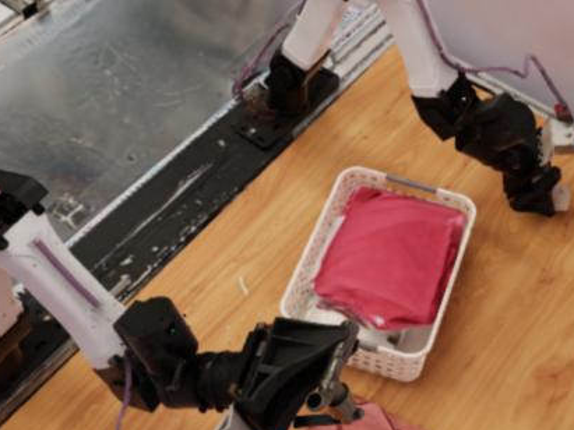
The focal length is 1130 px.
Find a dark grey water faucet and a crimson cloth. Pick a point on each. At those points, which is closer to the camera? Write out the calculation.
Dark grey water faucet: at (337, 394), depth ≈ 111.9 cm
Crimson cloth: at (411, 242), depth ≈ 159.2 cm
Compare the depths: 111.9 < 159.2
Closer: dark grey water faucet
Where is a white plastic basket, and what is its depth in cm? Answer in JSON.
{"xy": [409, 369], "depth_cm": 156.3}
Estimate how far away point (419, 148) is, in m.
1.837
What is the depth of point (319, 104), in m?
1.889
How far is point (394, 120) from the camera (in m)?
1.874
